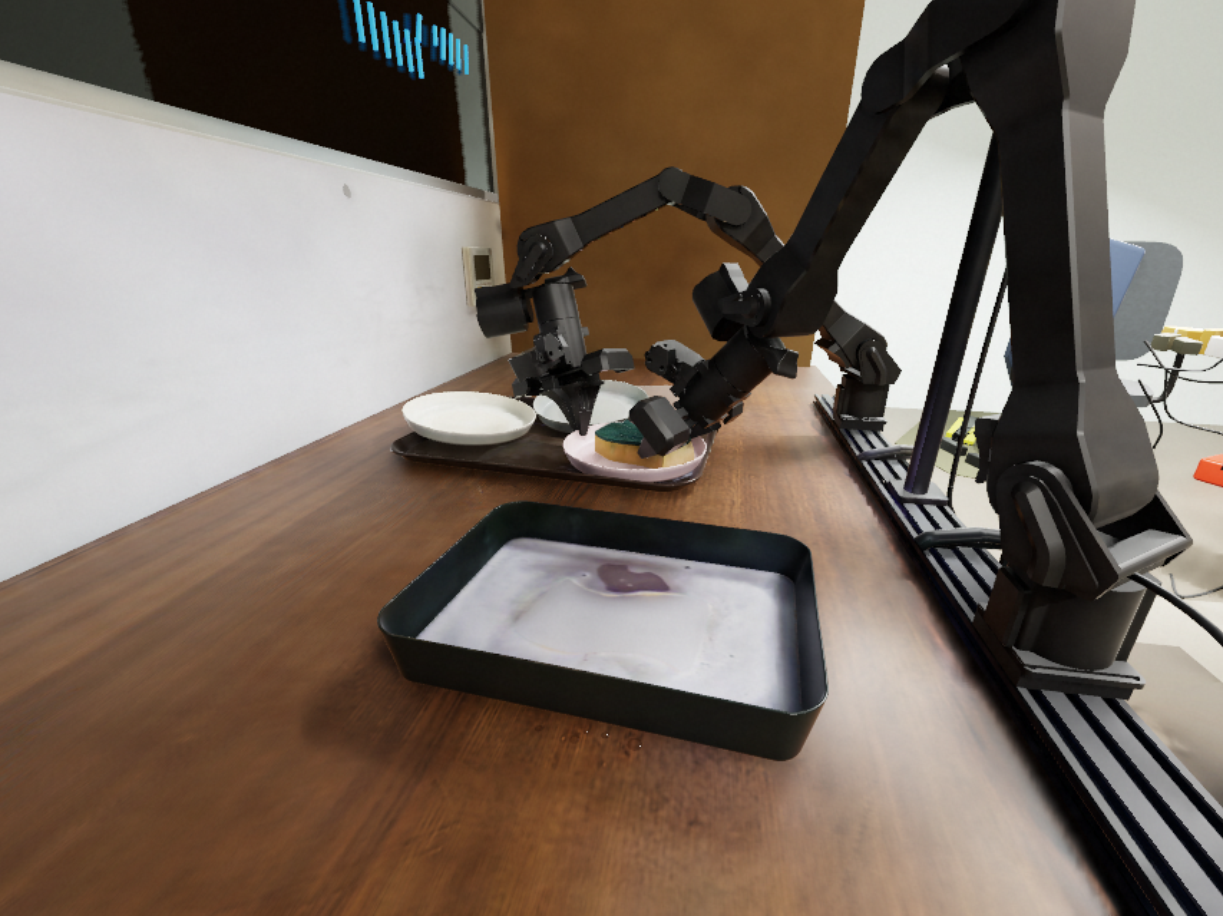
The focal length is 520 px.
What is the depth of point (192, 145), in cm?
53.3
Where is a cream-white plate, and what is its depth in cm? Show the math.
Pixel: (459, 417)
Endpoints: (404, 418), (534, 418)
Size in the image = 534 - 404 = 130 px
True size ≈ 18.2 cm
Distance = focal length × true size / size in the image = 520 × 18.2 / 130 = 72.8 cm
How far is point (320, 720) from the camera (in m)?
0.298
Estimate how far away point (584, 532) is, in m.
0.460
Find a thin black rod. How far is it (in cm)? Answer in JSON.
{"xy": [985, 350], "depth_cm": 47.5}
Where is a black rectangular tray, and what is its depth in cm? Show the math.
Pixel: (502, 599)
Endpoints: (424, 570), (825, 657)
Size in the image = √((825 - 424)² + (657 - 570)²) = 410 px
True size ≈ 27.6 cm
Distance = focal length × true size / size in the image = 520 × 27.6 / 410 = 35.0 cm
